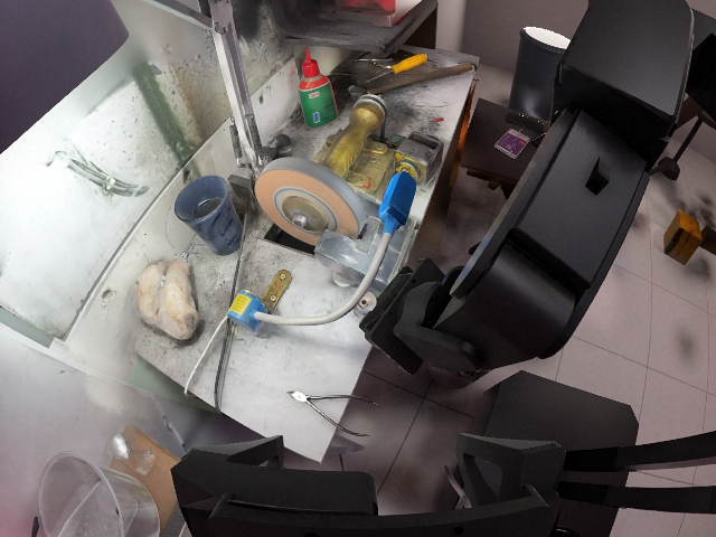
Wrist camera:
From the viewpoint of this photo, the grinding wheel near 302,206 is 40cm away.
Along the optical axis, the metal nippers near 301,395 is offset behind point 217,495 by 29cm.
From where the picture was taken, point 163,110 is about 36cm away.
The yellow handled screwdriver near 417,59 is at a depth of 71cm.
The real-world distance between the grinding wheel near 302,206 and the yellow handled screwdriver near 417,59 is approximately 57cm.
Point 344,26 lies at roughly 50cm from the camera.
